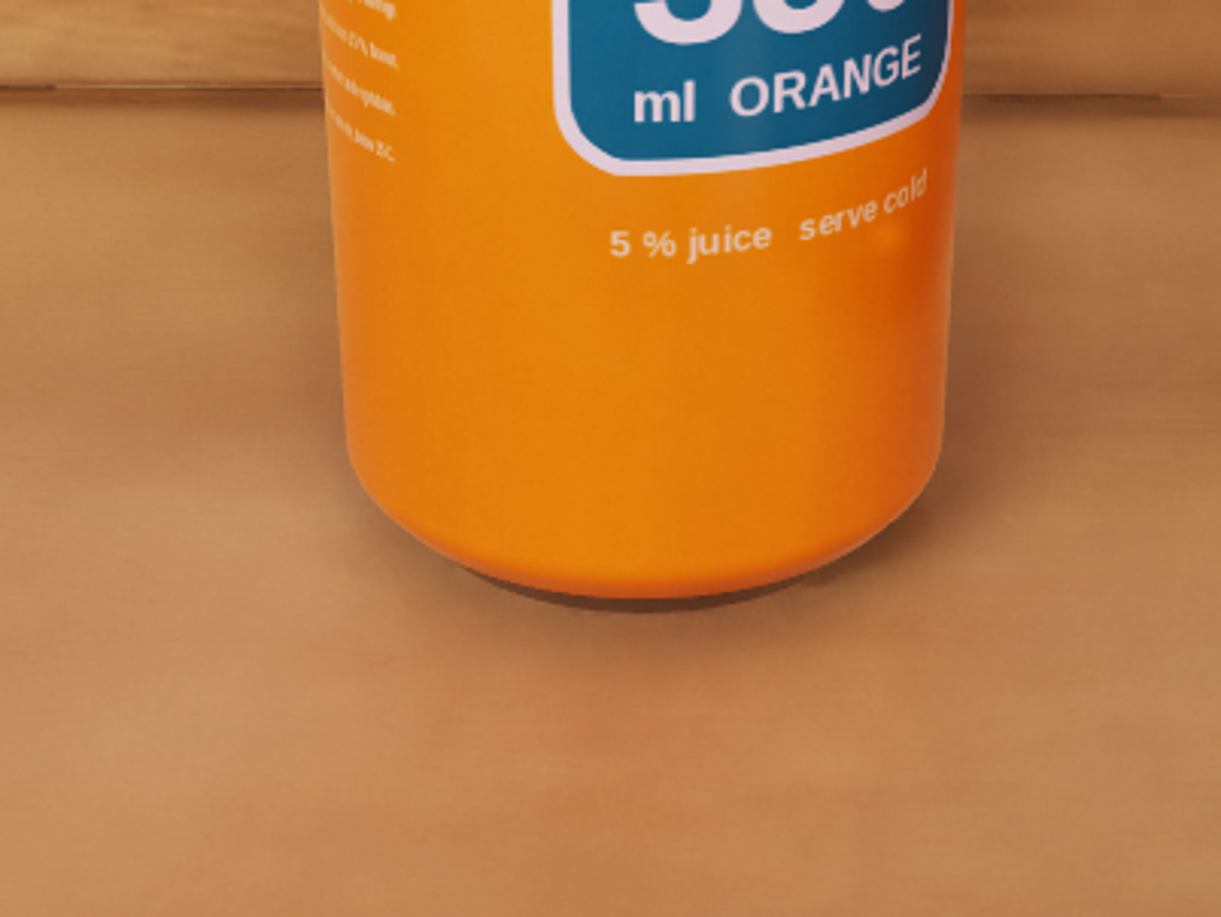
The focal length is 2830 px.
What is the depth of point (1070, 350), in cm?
35.3
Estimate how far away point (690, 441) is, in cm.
27.8
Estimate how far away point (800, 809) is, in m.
0.266
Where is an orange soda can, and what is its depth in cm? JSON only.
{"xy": [654, 220], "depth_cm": 26.6}
